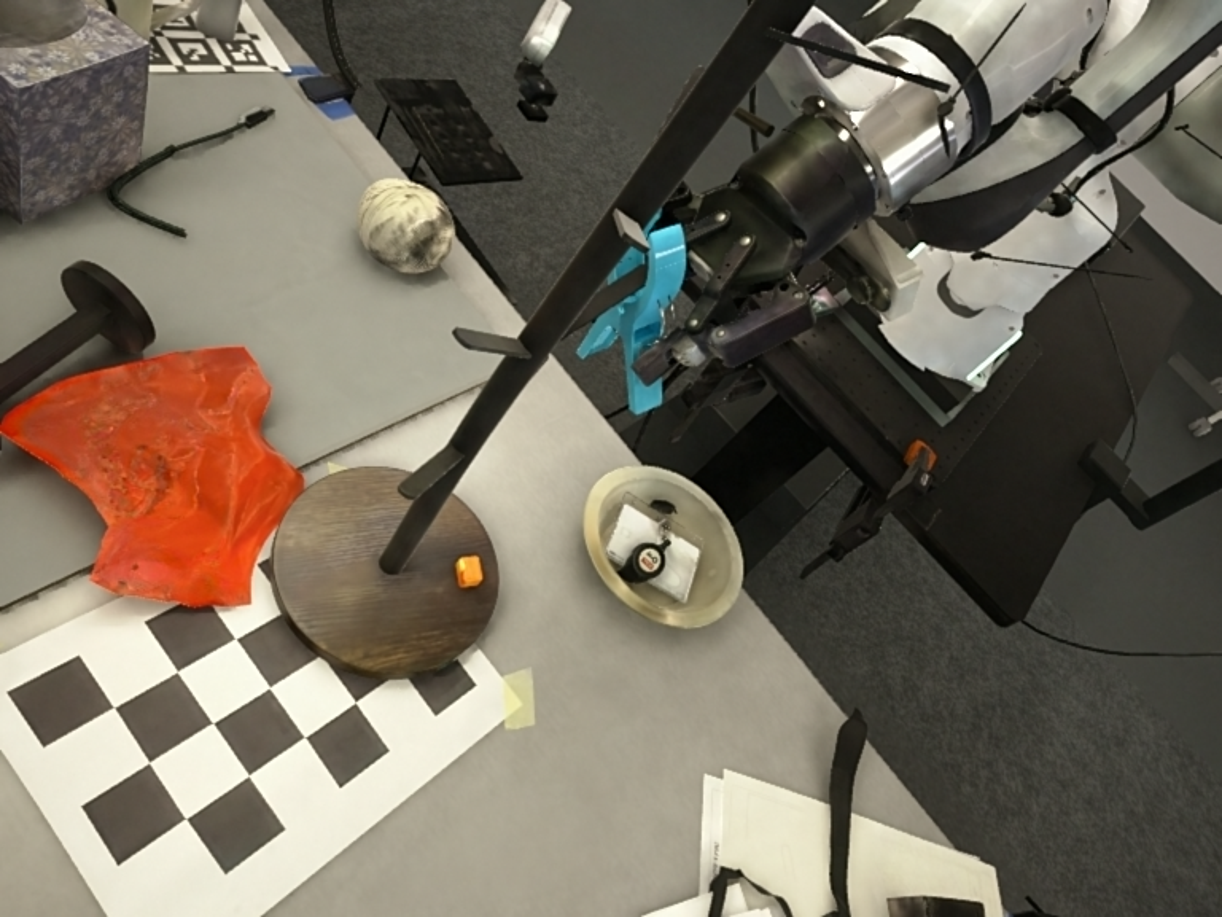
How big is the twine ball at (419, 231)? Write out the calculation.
Real size ≈ 8.9 cm
Edges: (358, 211), (453, 243)
Apparent size = √((453 - 358)² + (243 - 211)²) = 100 px
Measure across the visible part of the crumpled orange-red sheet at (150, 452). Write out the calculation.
Real size ≈ 17.8 cm
Edges: (120, 366), (205, 604)
Apparent size = √((205 - 120)² + (604 - 366)²) = 253 px
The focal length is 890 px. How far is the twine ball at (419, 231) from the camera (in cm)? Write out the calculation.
Depth = focal length × real size / apparent size = 890 × 8.9 / 100 = 79.2 cm
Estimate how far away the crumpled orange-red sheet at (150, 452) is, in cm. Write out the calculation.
Depth = focal length × real size / apparent size = 890 × 17.8 / 253 = 62.6 cm
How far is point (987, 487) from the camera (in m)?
1.02
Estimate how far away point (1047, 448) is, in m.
1.14
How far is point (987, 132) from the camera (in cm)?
52.6
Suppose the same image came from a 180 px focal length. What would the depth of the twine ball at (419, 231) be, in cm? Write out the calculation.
Depth = focal length × real size / apparent size = 180 × 8.9 / 100 = 16.0 cm
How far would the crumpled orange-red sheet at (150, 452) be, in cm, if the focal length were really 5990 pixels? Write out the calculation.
Depth = focal length × real size / apparent size = 5990 × 17.8 / 253 = 421.4 cm
